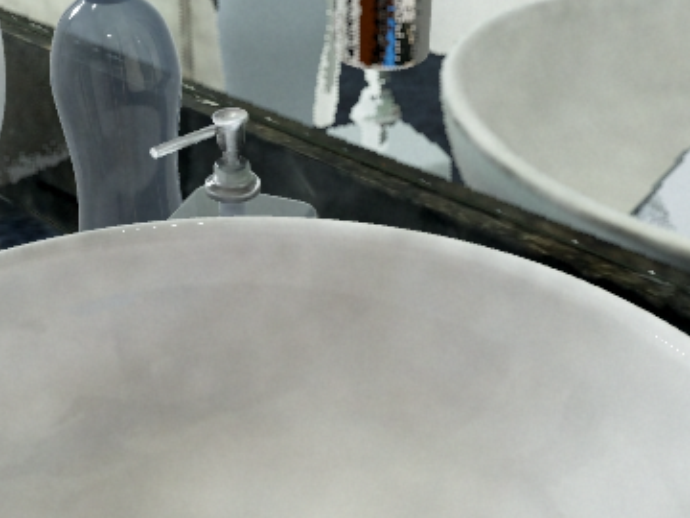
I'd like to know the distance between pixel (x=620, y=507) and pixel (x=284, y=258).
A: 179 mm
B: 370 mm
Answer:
A
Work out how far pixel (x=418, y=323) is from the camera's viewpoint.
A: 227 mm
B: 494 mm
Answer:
B
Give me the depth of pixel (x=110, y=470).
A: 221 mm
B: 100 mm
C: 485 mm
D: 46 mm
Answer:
C
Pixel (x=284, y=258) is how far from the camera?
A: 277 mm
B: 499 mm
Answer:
B
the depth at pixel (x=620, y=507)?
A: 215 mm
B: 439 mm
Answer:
B
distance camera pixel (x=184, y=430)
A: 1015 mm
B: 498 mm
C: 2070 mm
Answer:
B
